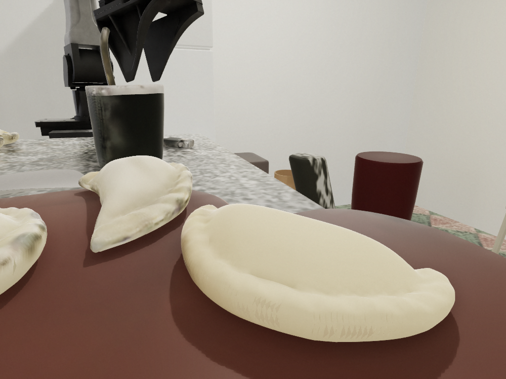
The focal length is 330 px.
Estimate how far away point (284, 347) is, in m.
0.085
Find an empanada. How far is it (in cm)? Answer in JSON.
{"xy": [371, 301], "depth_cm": 8.0}
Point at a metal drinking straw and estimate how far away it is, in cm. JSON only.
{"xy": [109, 80], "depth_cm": 34.6}
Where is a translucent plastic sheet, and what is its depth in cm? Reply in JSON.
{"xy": [29, 178], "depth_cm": 26.2}
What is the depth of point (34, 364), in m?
0.079
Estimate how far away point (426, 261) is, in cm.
12.9
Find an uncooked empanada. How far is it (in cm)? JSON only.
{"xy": [132, 191], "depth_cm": 15.0}
